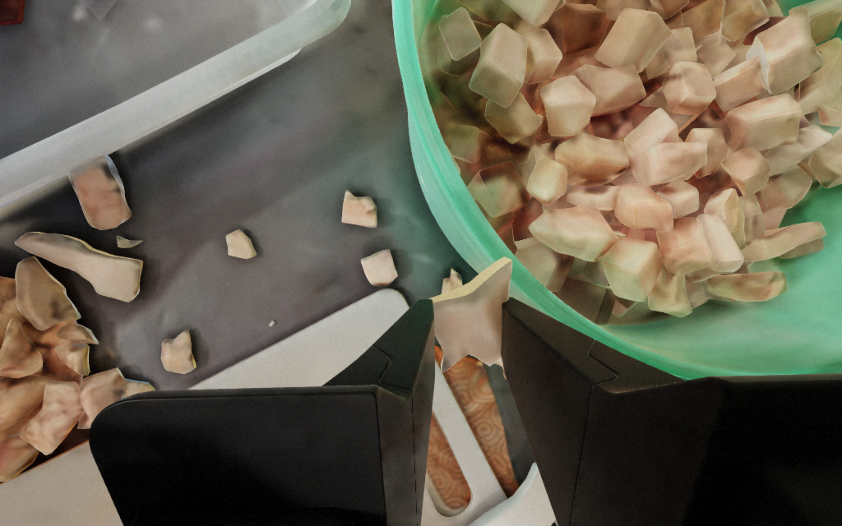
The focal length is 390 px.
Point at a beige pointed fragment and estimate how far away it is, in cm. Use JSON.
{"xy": [474, 318], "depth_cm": 10.3}
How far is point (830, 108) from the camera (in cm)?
22.1
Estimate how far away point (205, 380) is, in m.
0.26
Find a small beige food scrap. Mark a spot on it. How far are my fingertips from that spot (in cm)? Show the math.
Where the fingertips would meet: at (462, 316), depth ≈ 11.3 cm
Small beige food scrap: at (182, 363), depth ≈ 25.3 cm
Ahead = object depth − fingertip depth = 25.3 − 11.3 = 14.0 cm
Right of the fingertips ≈ -16.6 cm
Down from the fingertips ≈ 5.0 cm
Straight-line distance = √(ahead² + right² + down²) = √(14.0² + (-16.6)² + 5.0²) = 22.3 cm
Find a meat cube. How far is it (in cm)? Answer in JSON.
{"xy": [680, 251], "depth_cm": 16.9}
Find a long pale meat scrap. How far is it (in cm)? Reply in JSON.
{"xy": [114, 280], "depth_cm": 24.6}
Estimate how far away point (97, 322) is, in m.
0.25
